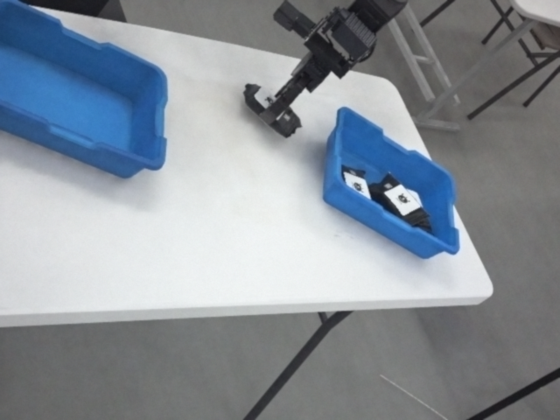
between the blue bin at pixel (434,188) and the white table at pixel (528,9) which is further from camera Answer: white table
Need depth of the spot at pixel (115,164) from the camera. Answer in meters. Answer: 1.53
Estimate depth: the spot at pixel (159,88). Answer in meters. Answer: 1.64
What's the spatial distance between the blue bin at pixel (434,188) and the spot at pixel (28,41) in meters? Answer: 0.93
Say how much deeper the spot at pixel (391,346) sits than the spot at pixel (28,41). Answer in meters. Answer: 1.39
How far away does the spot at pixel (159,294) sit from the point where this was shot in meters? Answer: 1.48
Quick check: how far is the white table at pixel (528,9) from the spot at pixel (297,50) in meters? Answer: 0.87
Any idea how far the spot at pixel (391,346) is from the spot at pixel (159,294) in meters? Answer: 1.60
